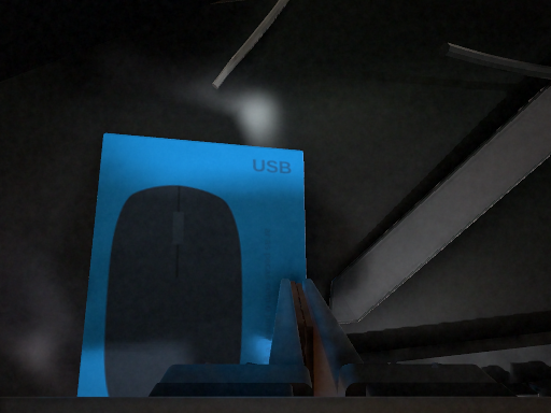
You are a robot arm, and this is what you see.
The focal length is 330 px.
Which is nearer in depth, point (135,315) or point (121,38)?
Point (135,315).
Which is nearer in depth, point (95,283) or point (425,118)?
Point (95,283).
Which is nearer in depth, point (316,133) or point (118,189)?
Point (118,189).
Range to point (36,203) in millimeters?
202mm.
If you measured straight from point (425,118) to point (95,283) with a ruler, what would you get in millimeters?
197mm.
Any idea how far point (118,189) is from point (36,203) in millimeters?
98mm.
